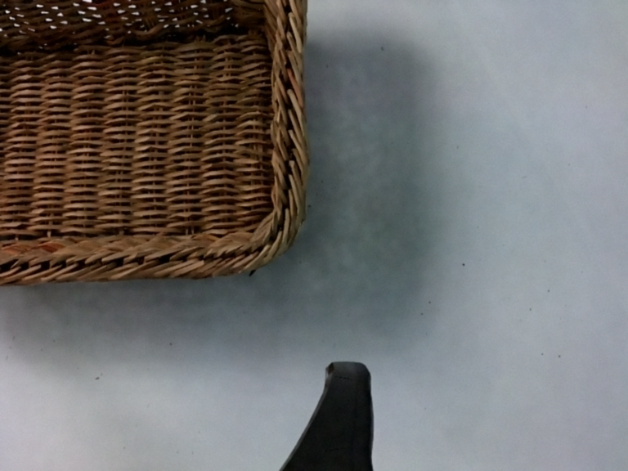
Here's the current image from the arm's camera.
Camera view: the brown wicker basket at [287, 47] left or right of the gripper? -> left
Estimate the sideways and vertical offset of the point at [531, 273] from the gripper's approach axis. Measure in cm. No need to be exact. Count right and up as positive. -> (8, -9)
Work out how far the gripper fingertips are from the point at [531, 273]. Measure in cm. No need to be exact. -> 29
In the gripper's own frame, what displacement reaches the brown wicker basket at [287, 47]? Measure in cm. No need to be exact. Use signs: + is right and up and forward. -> (-6, 3, 30)
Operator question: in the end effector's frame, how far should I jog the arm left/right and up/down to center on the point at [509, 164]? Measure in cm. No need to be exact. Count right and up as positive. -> (7, -4)
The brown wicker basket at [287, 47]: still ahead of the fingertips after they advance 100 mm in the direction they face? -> Yes
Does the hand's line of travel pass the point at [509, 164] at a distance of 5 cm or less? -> No
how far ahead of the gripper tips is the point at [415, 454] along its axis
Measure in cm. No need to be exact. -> 22
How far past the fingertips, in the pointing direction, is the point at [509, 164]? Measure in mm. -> 296
